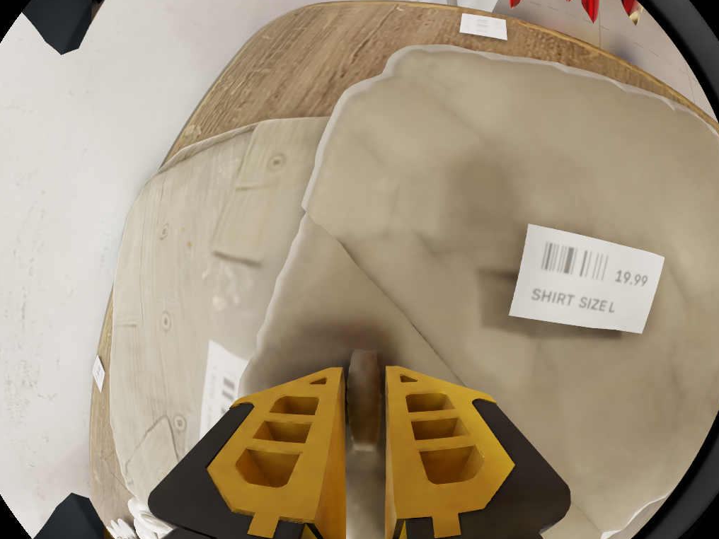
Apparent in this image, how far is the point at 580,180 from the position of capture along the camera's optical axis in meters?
0.111

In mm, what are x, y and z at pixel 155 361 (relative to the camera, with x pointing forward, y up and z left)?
(175, -69, 153)

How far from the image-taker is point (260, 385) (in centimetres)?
9.7

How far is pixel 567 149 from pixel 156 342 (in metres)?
0.291

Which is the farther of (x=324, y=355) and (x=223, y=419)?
(x=324, y=355)

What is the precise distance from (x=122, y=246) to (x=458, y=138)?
12.82 inches

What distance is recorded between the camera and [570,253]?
0.086 meters

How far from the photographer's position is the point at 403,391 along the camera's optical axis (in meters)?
0.069

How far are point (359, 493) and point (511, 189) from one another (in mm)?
145

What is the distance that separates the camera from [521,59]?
14.0 centimetres

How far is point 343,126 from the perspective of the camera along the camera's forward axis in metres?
0.157

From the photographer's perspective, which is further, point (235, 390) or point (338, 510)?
point (235, 390)

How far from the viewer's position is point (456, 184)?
0.130 meters

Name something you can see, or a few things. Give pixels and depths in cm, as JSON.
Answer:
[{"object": "white paper label", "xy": [497, 27], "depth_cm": 16.4}]

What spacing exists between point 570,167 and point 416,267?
9.5 cm

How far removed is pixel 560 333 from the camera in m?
0.110

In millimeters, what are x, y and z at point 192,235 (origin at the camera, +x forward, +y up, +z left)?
(186, 25, 120)

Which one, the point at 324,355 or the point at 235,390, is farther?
the point at 235,390
